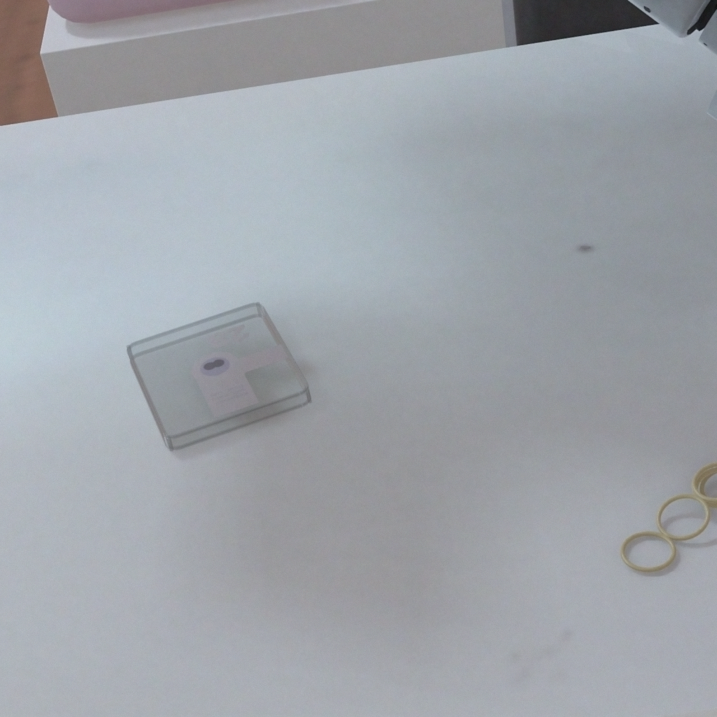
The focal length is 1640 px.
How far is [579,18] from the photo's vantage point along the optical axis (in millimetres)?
1016

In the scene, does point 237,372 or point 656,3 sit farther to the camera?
point 237,372

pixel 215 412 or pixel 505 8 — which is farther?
pixel 505 8

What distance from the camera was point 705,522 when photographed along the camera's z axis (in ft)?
2.00

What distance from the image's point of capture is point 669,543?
60.9 cm

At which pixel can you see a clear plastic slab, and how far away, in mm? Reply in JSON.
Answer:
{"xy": [186, 398], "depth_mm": 708}

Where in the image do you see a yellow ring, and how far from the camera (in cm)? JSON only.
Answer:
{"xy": [648, 532], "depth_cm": 61.4}

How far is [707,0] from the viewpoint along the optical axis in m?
0.65

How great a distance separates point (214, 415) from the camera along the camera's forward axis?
0.70 metres

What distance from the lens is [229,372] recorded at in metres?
0.72

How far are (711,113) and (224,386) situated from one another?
241mm

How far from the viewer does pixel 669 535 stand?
61.1cm

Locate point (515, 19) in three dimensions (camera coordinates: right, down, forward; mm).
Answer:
(98, -212, 1029)

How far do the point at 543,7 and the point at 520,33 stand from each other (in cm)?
2.6

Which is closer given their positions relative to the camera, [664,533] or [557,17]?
[664,533]

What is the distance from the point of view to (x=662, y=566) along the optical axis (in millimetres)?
600

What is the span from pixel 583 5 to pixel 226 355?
1.334 feet

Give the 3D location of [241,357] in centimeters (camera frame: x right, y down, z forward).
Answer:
(-5.2, 0.0, 72.5)
